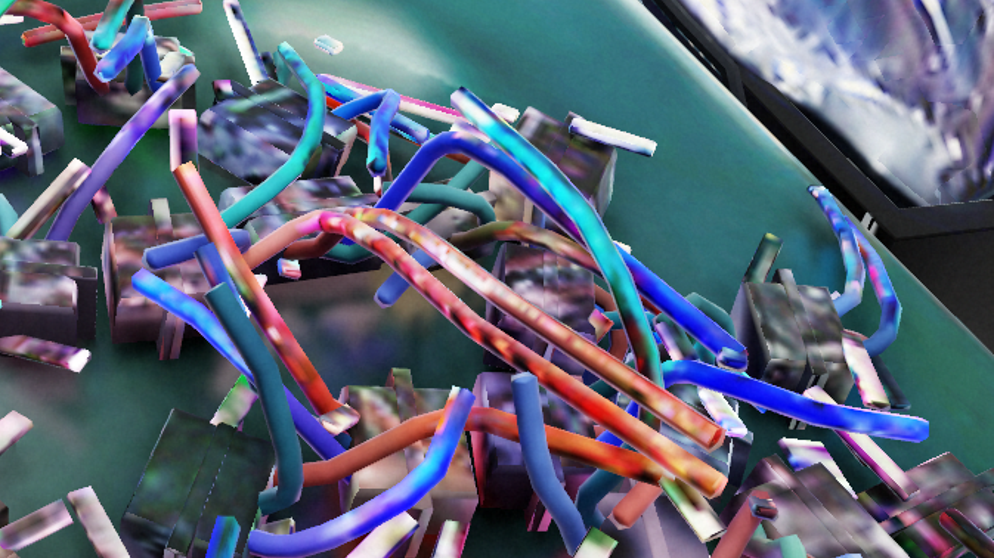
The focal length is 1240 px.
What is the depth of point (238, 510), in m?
0.169
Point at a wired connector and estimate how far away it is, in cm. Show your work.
Location: (790, 356)
Endpoints: (732, 307), (896, 295)
Span in pixels = sqrt((896 - 732)**2 + (307 - 295)**2) = 164 px
True span ~ 3.0 cm
Depth = focal length * true span / span in pixels = 1240 * 3.0 / 164 = 22.7 cm
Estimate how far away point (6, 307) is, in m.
0.189
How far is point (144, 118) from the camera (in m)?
0.208
